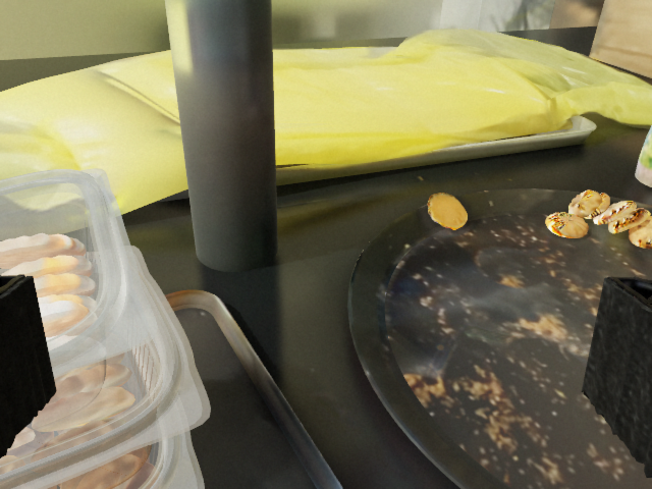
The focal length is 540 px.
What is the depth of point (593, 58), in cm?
110.3
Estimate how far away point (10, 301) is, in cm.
9.4
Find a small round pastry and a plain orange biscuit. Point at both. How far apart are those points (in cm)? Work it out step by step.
Small round pastry: at (590, 201), depth: about 52.4 cm
Plain orange biscuit: at (446, 205), depth: about 52.7 cm
Gap across the image: about 13.8 cm
Depth gap = 52.7 - 52.4 = 0.3 cm
Total distance = sqrt(gap across the image^2 + depth gap^2) = sqrt(13.8^2 + 0.3^2) = 13.8 cm
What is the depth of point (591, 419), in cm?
33.3
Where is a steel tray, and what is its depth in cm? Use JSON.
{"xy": [535, 143], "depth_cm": 68.1}
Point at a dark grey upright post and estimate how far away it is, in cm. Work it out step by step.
Position in the image: (232, 111)
Edge pixels: (181, 136), (275, 134)
Size in pixels = sqrt((275 - 181)^2 + (136 - 134)^2) = 94 px
True size: about 7.0 cm
Distance = focal length * true size / size in pixels = 540 * 7.0 / 94 = 40.2 cm
